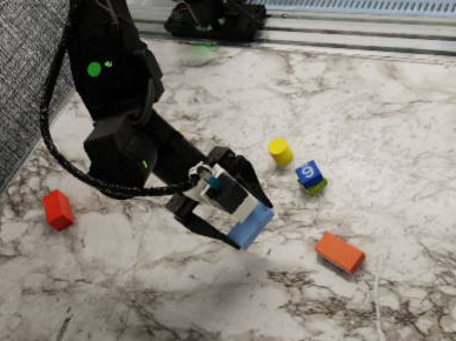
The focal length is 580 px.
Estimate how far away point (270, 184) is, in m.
0.847
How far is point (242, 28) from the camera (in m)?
1.019
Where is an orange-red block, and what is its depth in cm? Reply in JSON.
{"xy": [336, 253], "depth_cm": 73.4}
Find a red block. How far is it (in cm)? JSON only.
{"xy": [63, 208], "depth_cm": 92.4}
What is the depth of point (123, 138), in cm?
58.5
